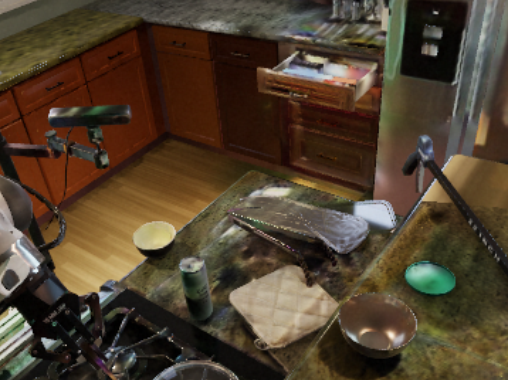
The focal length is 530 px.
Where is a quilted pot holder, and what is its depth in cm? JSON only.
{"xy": [267, 304], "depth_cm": 120.1}
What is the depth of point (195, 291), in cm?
113.6
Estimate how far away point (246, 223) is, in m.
1.412
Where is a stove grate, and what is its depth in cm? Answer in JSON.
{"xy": [53, 367], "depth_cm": 111.1}
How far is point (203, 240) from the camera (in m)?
1.422
